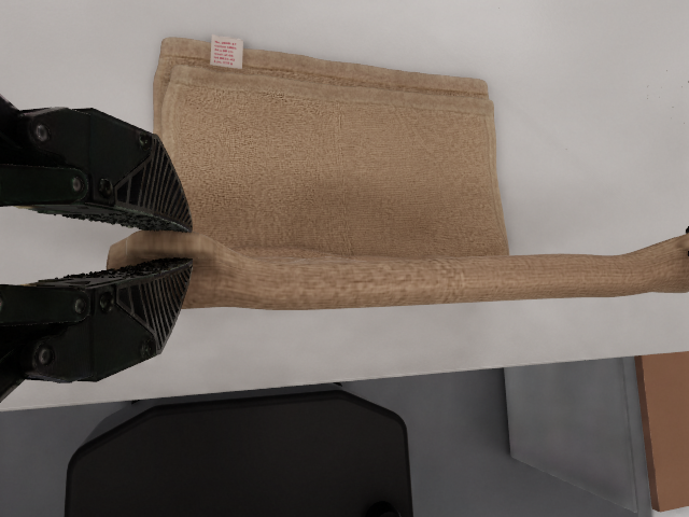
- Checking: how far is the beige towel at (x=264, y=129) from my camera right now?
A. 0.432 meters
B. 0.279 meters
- A.
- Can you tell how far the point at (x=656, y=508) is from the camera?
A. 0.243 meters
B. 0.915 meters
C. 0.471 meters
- B.
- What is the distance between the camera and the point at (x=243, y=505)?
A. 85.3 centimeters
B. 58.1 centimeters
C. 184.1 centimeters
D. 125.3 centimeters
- A.
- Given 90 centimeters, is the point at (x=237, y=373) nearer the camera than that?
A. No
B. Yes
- B.
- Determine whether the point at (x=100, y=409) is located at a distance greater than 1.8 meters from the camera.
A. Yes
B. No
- B.
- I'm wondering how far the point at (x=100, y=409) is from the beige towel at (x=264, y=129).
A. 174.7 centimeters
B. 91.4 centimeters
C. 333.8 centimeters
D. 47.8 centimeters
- B.
